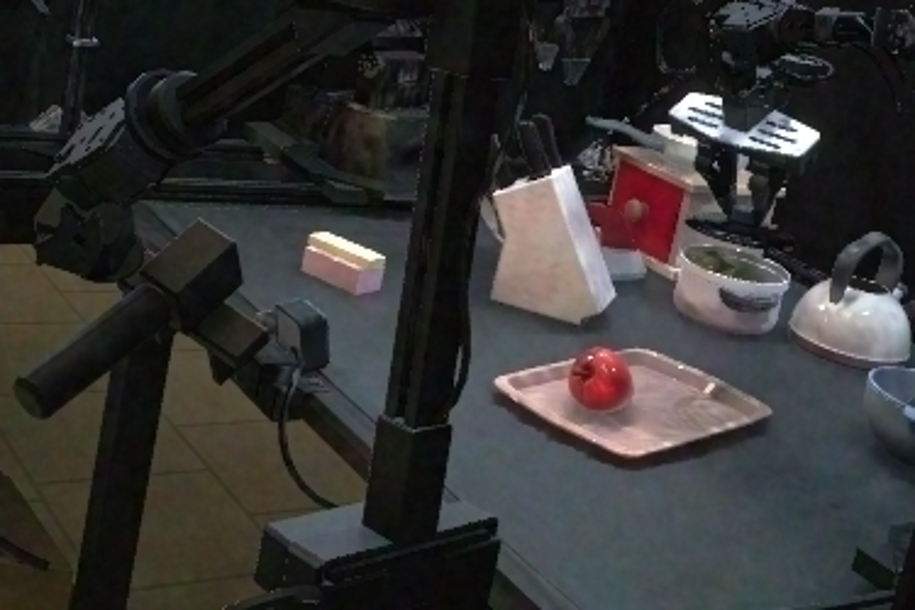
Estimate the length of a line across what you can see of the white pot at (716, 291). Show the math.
True size ~ 10.9 cm
Opposite edges: (678, 277), (780, 302)
Size in the image = sqrt((780 - 678)**2 + (302 - 277)**2) = 105 px
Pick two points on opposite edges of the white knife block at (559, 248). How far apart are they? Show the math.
True size ~ 10.5 cm
Opposite edges: (495, 272), (595, 236)
Size in the image = sqrt((595 - 495)**2 + (272 - 236)**2) = 106 px
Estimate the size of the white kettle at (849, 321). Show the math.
True size ~ 11.9 cm
Opposite edges: (849, 244), (849, 365)
Size in the image = 365 - 244 = 121 px
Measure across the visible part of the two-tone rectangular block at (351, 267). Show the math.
True size ~ 7.9 cm
Opposite edges: (305, 248), (382, 280)
Size in the image = sqrt((382 - 305)**2 + (280 - 248)**2) = 83 px
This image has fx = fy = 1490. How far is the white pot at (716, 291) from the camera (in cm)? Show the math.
Depth = focal length * true size / size in the image = 1490 * 10.9 / 105 = 154.7 cm
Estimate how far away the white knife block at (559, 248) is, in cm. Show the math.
Depth = focal length * true size / size in the image = 1490 * 10.5 / 106 = 147.6 cm
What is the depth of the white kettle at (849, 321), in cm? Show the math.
Depth = focal length * true size / size in the image = 1490 * 11.9 / 121 = 146.5 cm
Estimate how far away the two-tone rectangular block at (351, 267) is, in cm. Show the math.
Depth = focal length * true size / size in the image = 1490 * 7.9 / 83 = 141.8 cm
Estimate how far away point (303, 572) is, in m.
0.59
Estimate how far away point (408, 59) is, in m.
1.67
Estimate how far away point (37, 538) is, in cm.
163.6
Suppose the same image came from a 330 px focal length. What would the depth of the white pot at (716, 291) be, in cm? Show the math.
Depth = focal length * true size / size in the image = 330 * 10.9 / 105 = 34.3 cm
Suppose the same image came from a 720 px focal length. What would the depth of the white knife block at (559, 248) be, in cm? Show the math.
Depth = focal length * true size / size in the image = 720 * 10.5 / 106 = 71.3 cm
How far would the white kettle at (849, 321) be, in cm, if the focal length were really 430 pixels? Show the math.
Depth = focal length * true size / size in the image = 430 * 11.9 / 121 = 42.3 cm
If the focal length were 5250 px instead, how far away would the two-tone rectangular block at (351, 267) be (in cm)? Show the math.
Depth = focal length * true size / size in the image = 5250 * 7.9 / 83 = 499.7 cm
